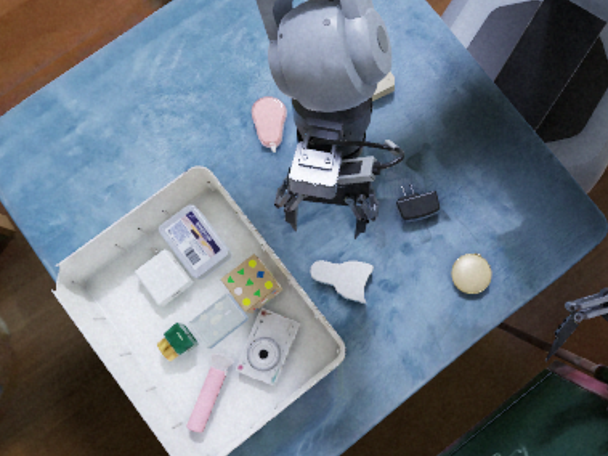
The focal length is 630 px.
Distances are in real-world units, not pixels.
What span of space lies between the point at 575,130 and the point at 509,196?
543 mm

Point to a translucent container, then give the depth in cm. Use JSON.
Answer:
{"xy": [228, 315], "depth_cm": 86.4}

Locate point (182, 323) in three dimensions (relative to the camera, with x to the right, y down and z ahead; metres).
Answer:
(-0.165, 0.131, 0.882)

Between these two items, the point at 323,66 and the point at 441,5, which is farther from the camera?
the point at 441,5

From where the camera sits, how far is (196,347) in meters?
0.889

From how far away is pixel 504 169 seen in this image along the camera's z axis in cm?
90.5

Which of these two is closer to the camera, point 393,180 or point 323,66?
point 323,66

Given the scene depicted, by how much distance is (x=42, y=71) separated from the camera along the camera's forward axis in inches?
68.61

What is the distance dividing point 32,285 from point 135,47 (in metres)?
0.881

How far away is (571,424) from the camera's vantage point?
2.770ft

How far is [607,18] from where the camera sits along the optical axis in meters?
0.858

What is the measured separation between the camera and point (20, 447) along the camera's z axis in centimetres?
156.7

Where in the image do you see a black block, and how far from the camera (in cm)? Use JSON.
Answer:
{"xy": [430, 204], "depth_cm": 88.0}

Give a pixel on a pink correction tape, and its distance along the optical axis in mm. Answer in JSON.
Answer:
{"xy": [270, 116], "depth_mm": 929}

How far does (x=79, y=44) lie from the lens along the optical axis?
5.745 feet

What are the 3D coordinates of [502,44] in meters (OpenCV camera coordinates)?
(0.445, -0.412, 1.372)

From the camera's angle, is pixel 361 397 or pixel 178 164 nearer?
pixel 361 397

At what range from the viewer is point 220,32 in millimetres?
975

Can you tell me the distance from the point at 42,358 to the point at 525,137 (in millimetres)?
1268

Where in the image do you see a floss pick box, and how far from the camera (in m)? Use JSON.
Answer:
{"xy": [201, 244], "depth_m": 0.881}

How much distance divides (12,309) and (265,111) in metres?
1.028
